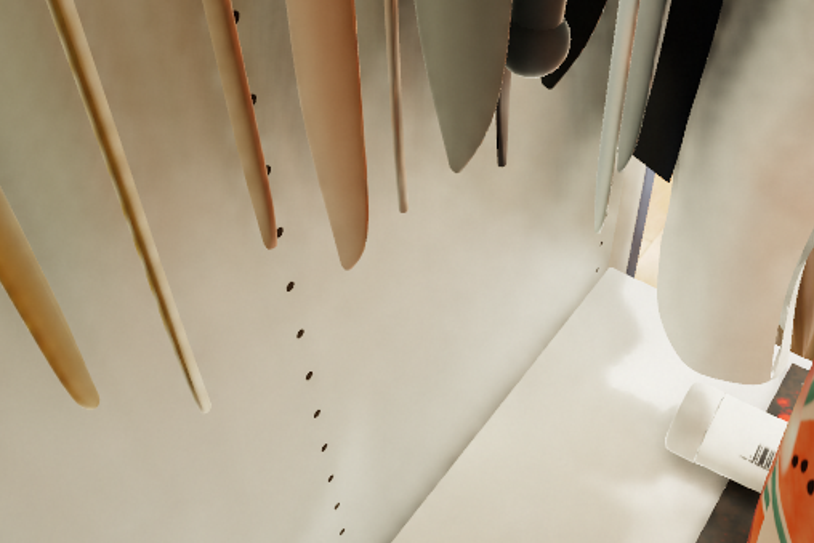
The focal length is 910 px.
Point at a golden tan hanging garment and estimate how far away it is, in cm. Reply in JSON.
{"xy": [44, 321], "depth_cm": 20.0}
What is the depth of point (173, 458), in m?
0.359
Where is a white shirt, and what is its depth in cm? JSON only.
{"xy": [721, 273], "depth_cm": 52.2}
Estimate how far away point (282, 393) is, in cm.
40.8
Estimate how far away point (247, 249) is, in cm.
33.9
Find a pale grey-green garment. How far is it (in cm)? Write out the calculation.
Position in the image: (643, 8)
Endpoints: (608, 73), (650, 82)
Span in the image = sqrt((650 - 608)^2 + (82 - 73)^2) = 43 px
Physical span: about 2.4 cm
Distance from the camera = focal length * physical span / span in the image = 910 * 2.4 / 43 = 50.8 cm
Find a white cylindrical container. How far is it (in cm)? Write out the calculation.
Position in the image: (694, 428)
Endpoints: (710, 469), (742, 402)
Span in the image = sqrt((742 - 710)^2 + (469 - 402)^2) = 74 px
Physical span: about 5.3 cm
Distance from the camera = focal length * physical span / span in the image = 910 * 5.3 / 74 = 65.2 cm
